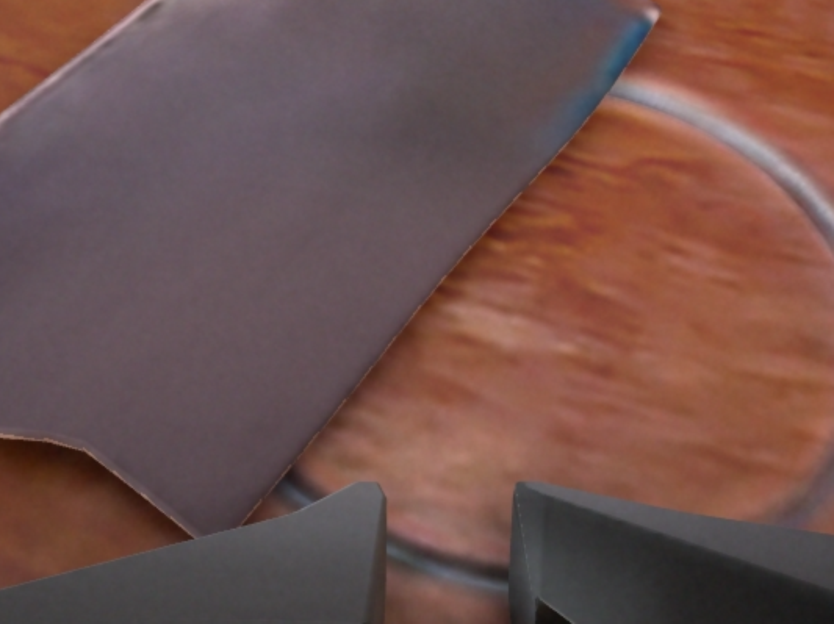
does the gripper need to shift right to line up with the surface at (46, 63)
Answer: No
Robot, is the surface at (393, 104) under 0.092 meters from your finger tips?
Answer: Yes
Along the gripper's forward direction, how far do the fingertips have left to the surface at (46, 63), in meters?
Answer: 0.069
